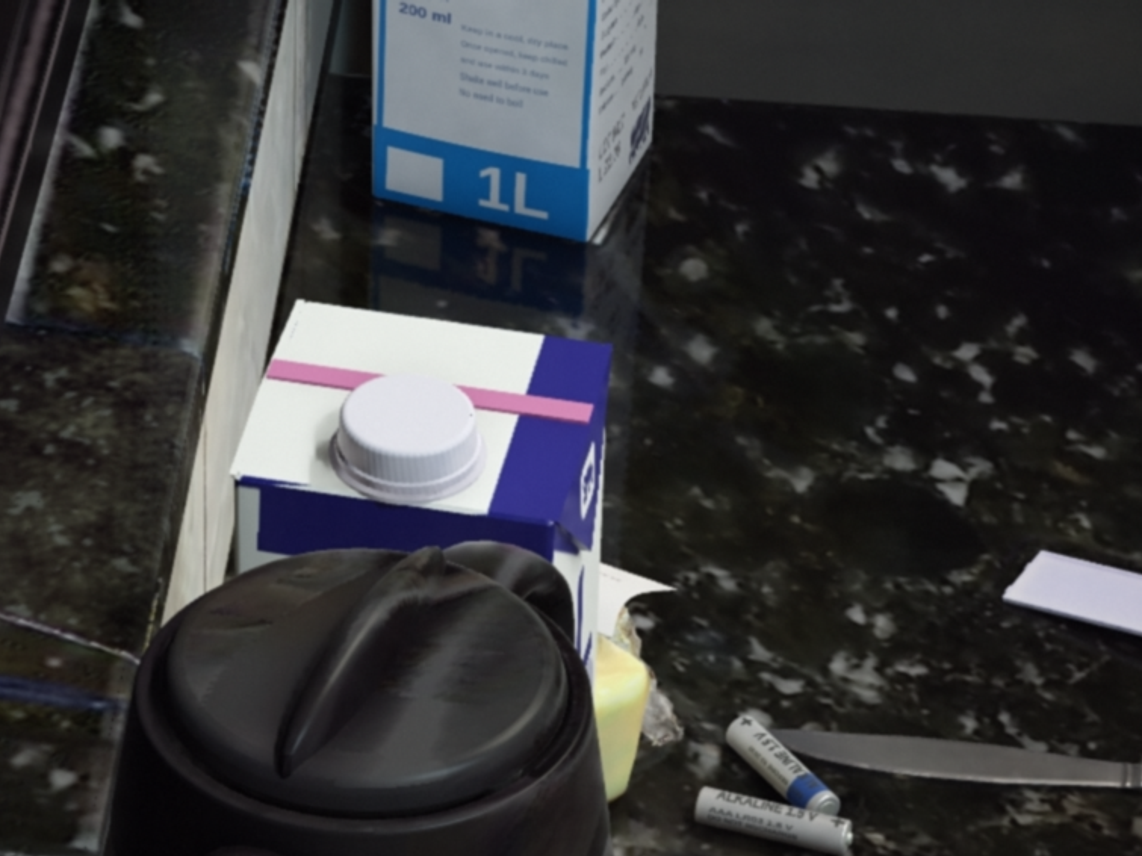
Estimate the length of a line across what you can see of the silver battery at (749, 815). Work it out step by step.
Actual span ≈ 4.5 cm
Endpoints: (695, 803), (851, 839)
Span in pixels = √((851 - 695)² + (839 - 803)²) = 160 px
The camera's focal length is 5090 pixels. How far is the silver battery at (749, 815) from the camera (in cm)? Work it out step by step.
Depth = focal length · actual span / span in pixels = 5090 · 4.5 / 160 = 143.2 cm
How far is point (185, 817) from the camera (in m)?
1.055
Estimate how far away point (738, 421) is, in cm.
160.1
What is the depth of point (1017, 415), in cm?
160.7
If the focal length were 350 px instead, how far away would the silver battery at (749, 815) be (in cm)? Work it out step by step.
Depth = focal length · actual span / span in pixels = 350 · 4.5 / 160 = 9.8 cm
